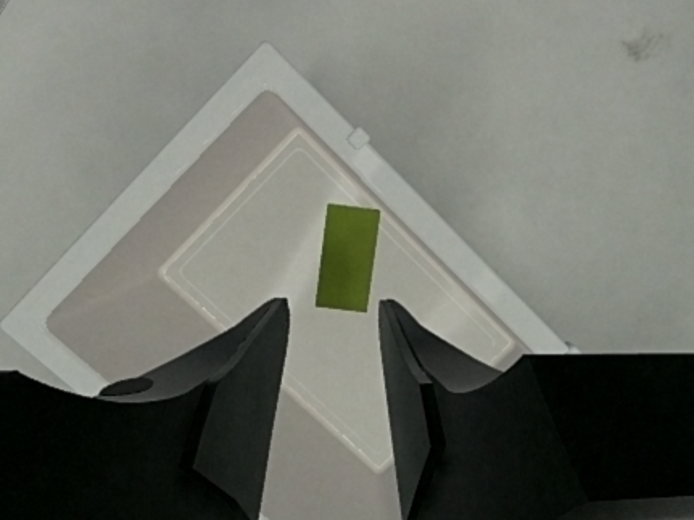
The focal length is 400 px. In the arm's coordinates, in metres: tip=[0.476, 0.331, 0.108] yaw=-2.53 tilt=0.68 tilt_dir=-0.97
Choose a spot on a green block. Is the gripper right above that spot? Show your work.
Green block: at (342, 245)
Where the gripper would land: (337, 269)
Error right in the picture ≈ 0.003 m
Error up in the picture ≈ 0.011 m
Picture right, in the arm's axes = (cos(yaw), sin(yaw)) = (cos(-2.53), sin(-2.53)) = (-0.819, -0.574)
Picture up, in the arm's axes = (-sin(yaw), cos(yaw)) = (0.574, -0.819)
Move = error right * picture right + error up * picture up = 0.003 * (-0.819, -0.574) + 0.011 * (0.574, -0.819) = (0.004, -0.011) m
Target = tip + move = (0.476, 0.331) + (0.004, -0.011) = (0.480, 0.320) m
Length of the move = sqrt(0.004^2 + (-0.011)^2) = 0.012 m
Lined up (within 0.02 m)? 0.012 < 0.02, so yes
